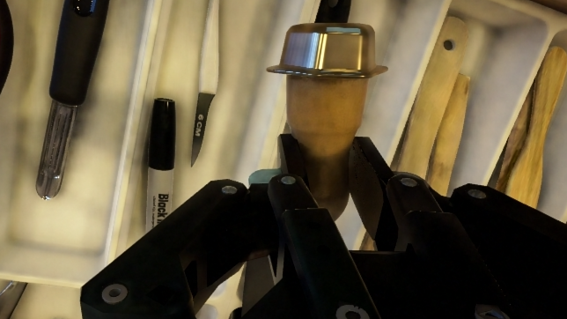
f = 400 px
Gripper-to-wooden spatula at column 526, row 192 alignment offset, please. Roughly is fine. Approximately 22 cm to the right and 11 cm down.
How far left/right must the TCP travel to sit in line with the black handled utensil at column 73, row 24? Roughly is fine. Maybe 15 cm to the left.
how far ahead of the gripper tips is the black handled utensil at column 73, row 24 along its axis
Roughly is fine. I'd say 13 cm.
how much further does the gripper need to advance to be level with the wooden spatula at column 526, row 192
Roughly is fine. 16 cm ahead.
